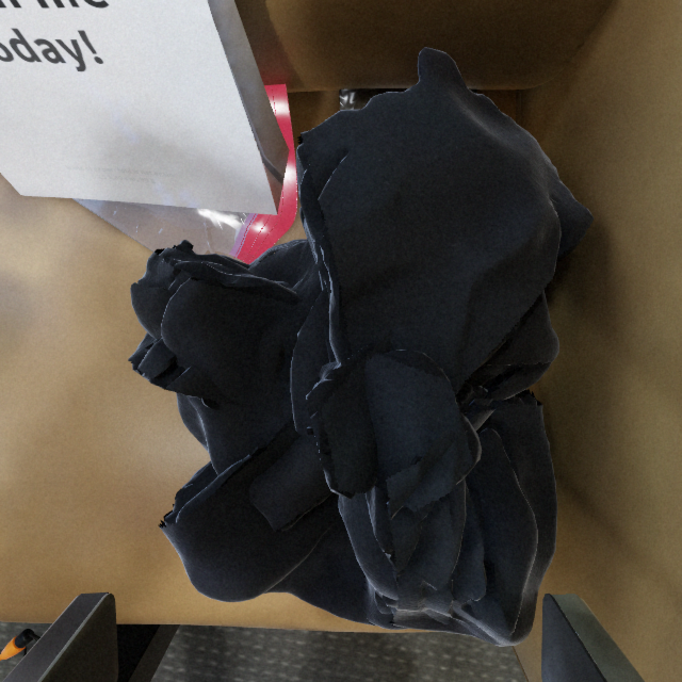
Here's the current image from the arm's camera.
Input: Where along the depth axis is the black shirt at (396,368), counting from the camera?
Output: 202 mm.
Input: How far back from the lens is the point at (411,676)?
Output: 940 mm.
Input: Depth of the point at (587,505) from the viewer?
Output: 310 mm.
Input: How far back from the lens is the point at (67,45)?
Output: 264 mm.
